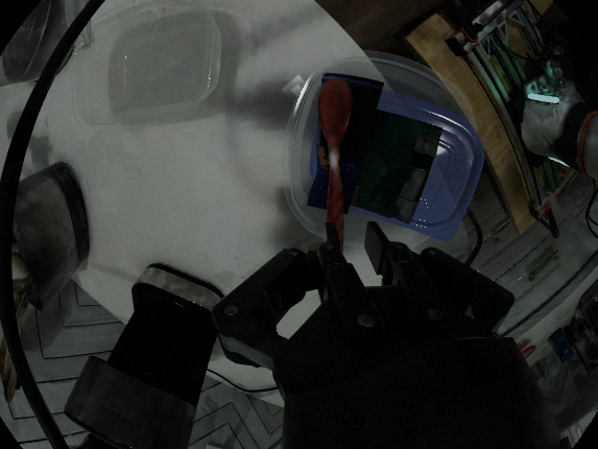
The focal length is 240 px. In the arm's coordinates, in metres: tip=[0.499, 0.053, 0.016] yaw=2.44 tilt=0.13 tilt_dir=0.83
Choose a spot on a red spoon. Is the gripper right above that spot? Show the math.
Red spoon: pixel (337, 111)
Going straight down, the gripper lands at: (342, 211)
Offset right in the image: about -0.007 m
Offset up in the image: about 0.082 m
Image right, in the arm's axes = (cos(yaw), sin(yaw)) = (cos(2.44), sin(2.44)) = (-0.764, 0.645)
Image up, in the arm's axes = (-sin(yaw), cos(yaw)) = (-0.645, -0.764)
Move = offset right * image right + offset up * image up = -0.007 * (-0.764, 0.645) + 0.082 * (-0.645, -0.764) = (-0.048, -0.067) m
New position = tip + move = (0.499, 0.053) + (-0.048, -0.067) = (0.451, -0.014) m
Distance to move = sqrt((-0.048)^2 + (-0.067)^2) = 0.082 m
Lined up (within 0.02 m)? 0.082 >= 0.02, so no
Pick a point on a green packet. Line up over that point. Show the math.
Green packet: pixel (386, 174)
Going straight down, the gripper lands at: (342, 211)
Offset right in the image: about 0.037 m
Offset up in the image: about 0.032 m
Image right, in the arm's axes = (cos(yaw), sin(yaw)) = (cos(2.44), sin(2.44)) = (-0.764, 0.645)
Image up, in the arm's axes = (-sin(yaw), cos(yaw)) = (-0.645, -0.764)
Move = offset right * image right + offset up * image up = 0.037 * (-0.764, 0.645) + 0.032 * (-0.645, -0.764) = (-0.049, -0.001) m
New position = tip + move = (0.499, 0.053) + (-0.049, -0.001) = (0.450, 0.052) m
Distance to move = sqrt((-0.049)^2 + (-0.001)^2) = 0.049 m
Lined up before moving (within 0.02 m)? 0.049 >= 0.02, so no
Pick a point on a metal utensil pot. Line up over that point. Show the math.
Metal utensil pot: pixel (61, 243)
Going straight down, the gripper lands at: (342, 211)
Offset right in the image: about -0.367 m
Offset up in the image: about -0.030 m
Image right, in the arm's axes = (cos(yaw), sin(yaw)) = (cos(2.44), sin(2.44)) = (-0.764, 0.645)
Image up, in the arm's axes = (-sin(yaw), cos(yaw)) = (-0.645, -0.764)
Move = offset right * image right + offset up * image up = -0.367 * (-0.764, 0.645) + (-0.030) * (-0.645, -0.764) = (0.300, -0.214) m
New position = tip + move = (0.499, 0.053) + (0.300, -0.214) = (0.799, -0.161) m
Distance to move = sqrt(0.300^2 + (-0.214)^2) = 0.369 m
Lined up before moving (within 0.02 m)? 0.369 >= 0.02, so no
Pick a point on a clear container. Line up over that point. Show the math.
Clear container: pixel (125, 73)
Going straight down, the gripper lands at: (342, 211)
Offset right in the image: about -0.226 m
Offset up in the image: about 0.152 m
Image right, in the arm's axes = (cos(yaw), sin(yaw)) = (cos(2.44), sin(2.44)) = (-0.764, 0.645)
Image up, in the arm's axes = (-sin(yaw), cos(yaw)) = (-0.645, -0.764)
Move = offset right * image right + offset up * image up = -0.226 * (-0.764, 0.645) + 0.152 * (-0.645, -0.764) = (0.075, -0.262) m
New position = tip + move = (0.499, 0.053) + (0.075, -0.262) = (0.574, -0.209) m
Distance to move = sqrt(0.075^2 + (-0.262)^2) = 0.273 m
Lined up before moving (within 0.02 m)? 0.273 >= 0.02, so no
